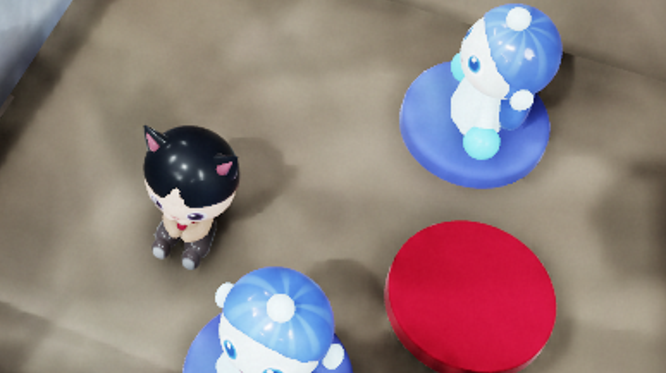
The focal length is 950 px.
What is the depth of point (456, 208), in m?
0.282
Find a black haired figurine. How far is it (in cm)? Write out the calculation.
Position in the image: (197, 157)
Edges: (150, 197), (233, 197)
Span in pixels = 233 − 150 = 83 px
Actual span ≈ 2.2 cm
Distance from the camera = focal length × actual span ÷ span in pixels = 950 × 2.2 ÷ 83 = 25.2 cm
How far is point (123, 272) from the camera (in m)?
0.272
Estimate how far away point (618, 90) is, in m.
0.305
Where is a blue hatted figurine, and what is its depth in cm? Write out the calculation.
Position in the image: (479, 122)
Edges: (426, 168), (561, 43)
Span in pixels = √((561 − 426)² + (168 − 43)²) = 184 px
Actual span ≈ 5.4 cm
Distance from the camera = focal length × actual span ÷ span in pixels = 950 × 5.4 ÷ 184 = 27.9 cm
